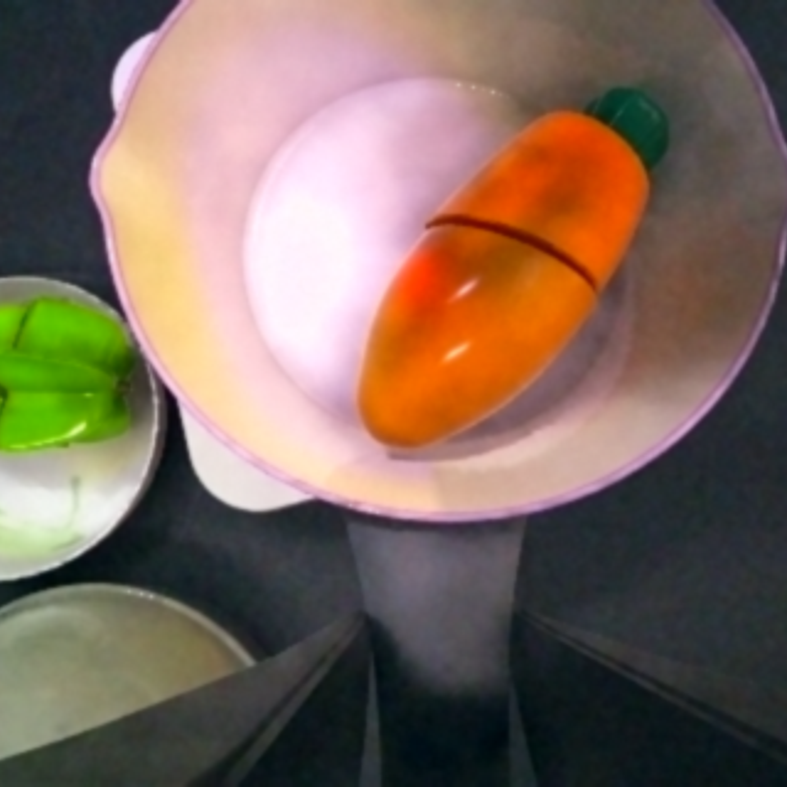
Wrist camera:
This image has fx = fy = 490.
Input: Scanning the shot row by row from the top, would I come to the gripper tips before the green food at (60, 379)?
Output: No
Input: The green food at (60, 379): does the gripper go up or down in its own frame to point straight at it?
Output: Up
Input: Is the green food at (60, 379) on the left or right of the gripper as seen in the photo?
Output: Left
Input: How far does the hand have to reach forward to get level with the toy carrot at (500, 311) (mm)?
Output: Approx. 16 mm
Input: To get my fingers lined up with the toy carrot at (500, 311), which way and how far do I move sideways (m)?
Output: 0.010 m right
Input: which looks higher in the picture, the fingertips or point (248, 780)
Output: The fingertips
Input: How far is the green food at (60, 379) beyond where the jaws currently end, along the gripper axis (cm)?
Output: Approx. 6.6 cm
